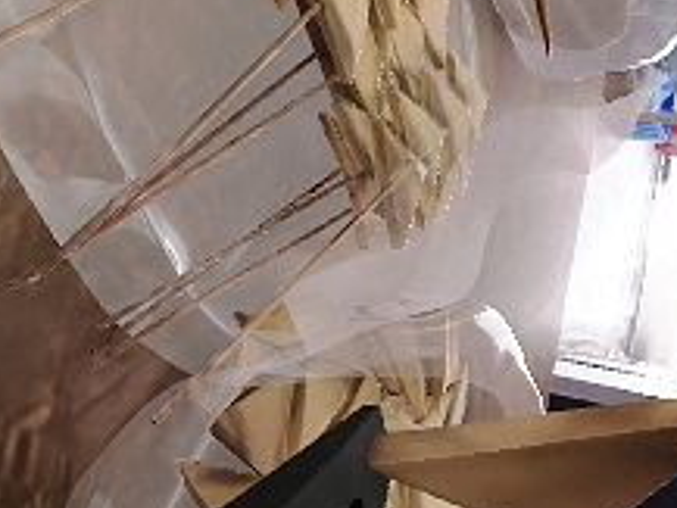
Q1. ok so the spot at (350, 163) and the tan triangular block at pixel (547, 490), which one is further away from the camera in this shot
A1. The spot at (350, 163)

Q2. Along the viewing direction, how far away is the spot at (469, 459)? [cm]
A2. 9.9 cm

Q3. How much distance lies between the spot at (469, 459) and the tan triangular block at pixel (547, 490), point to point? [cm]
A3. 1.6 cm

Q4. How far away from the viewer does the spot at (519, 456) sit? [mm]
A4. 98 mm

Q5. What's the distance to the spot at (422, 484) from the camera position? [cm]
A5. 10.3 cm

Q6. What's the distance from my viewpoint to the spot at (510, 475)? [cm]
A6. 10.1 cm

